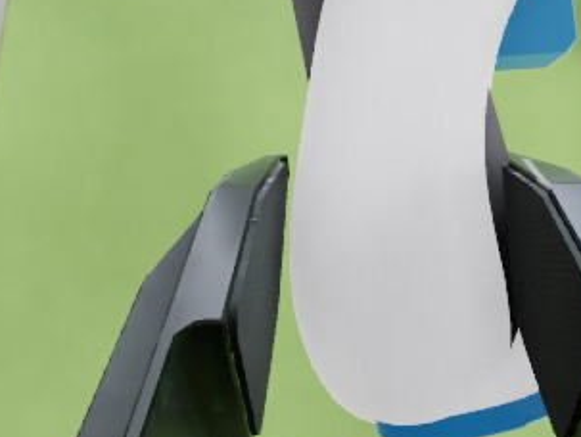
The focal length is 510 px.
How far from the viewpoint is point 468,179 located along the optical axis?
0.296 feet

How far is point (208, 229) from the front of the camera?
0.239 feet

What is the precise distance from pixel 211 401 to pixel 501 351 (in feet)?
0.17

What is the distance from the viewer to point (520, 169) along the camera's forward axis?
8.5 cm

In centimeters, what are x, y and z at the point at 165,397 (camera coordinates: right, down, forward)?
(-1.3, 1.8, 5.7)

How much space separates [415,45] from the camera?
0.09 metres

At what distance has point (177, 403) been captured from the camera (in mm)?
61

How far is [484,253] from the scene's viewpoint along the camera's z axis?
9.0 centimetres

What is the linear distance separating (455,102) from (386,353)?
0.05m

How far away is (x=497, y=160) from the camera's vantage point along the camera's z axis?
0.09 m

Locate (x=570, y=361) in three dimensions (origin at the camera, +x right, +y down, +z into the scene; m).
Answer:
(0.037, 0.018, 0.067)

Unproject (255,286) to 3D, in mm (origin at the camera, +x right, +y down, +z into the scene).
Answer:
(-4, 9, 74)

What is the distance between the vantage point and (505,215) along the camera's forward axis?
92mm

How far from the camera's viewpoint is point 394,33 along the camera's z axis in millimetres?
90

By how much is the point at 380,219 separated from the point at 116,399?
4.9 cm
